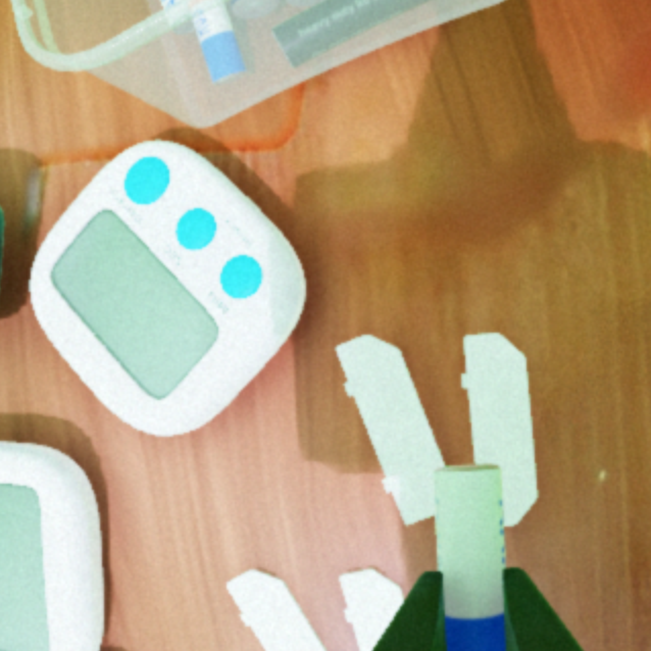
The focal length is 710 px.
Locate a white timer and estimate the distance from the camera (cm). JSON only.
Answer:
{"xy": [1, 566], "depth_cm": 18.9}

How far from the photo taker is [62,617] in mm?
182

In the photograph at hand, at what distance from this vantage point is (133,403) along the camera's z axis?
18.2cm

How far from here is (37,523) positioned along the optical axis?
0.615 feet

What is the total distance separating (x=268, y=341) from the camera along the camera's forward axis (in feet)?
0.59

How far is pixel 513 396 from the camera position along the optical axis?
180 millimetres

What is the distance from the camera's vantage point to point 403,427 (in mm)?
185
